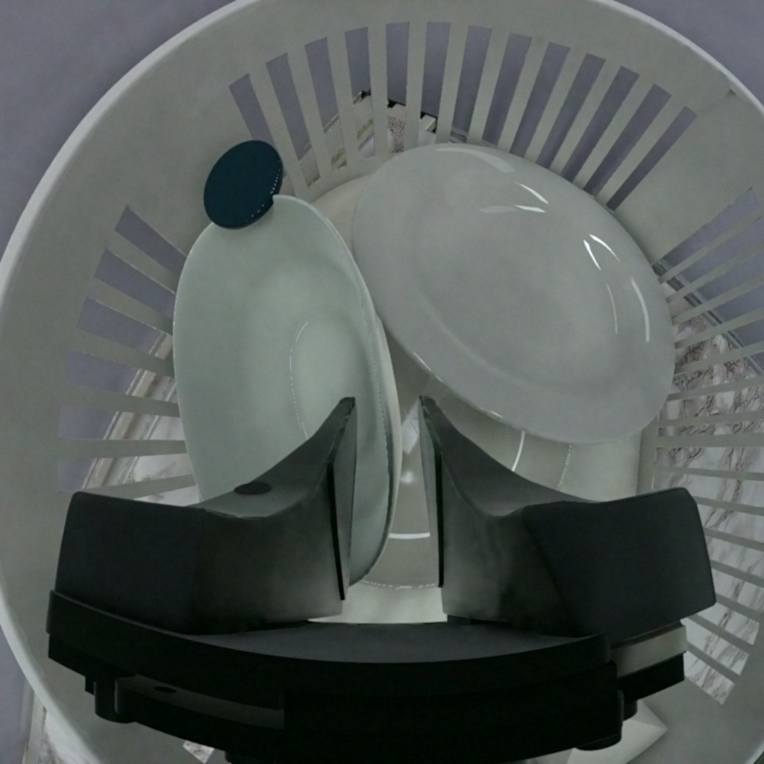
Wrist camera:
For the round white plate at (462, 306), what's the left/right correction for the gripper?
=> 3.9 centimeters to the right
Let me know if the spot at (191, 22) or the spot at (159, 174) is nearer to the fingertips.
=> The spot at (159, 174)
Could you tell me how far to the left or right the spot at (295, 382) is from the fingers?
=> 4.9 centimeters to the left
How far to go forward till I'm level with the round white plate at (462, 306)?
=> Around 6.0 centimeters
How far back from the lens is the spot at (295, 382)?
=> Around 20.6 centimeters
